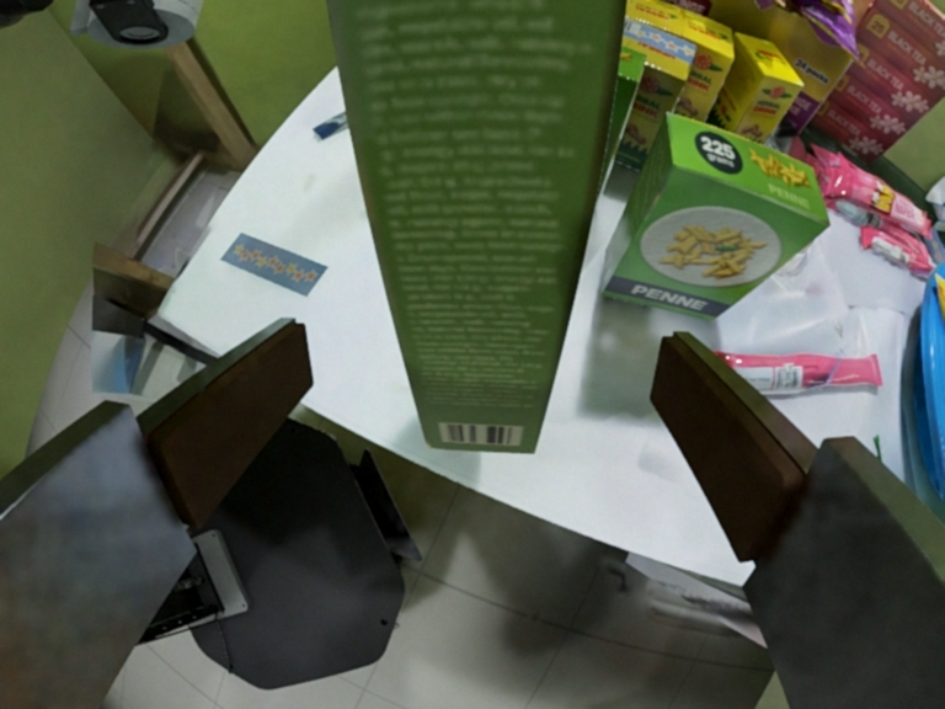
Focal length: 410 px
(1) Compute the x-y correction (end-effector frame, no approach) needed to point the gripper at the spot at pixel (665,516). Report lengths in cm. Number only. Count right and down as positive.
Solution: [+12.3, +16.6]
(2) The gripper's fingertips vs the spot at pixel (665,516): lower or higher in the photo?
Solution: higher
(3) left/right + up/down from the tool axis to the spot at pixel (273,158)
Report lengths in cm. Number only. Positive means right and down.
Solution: [-22.7, -7.9]
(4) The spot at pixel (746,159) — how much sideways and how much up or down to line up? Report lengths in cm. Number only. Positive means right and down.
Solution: [+12.5, -6.1]
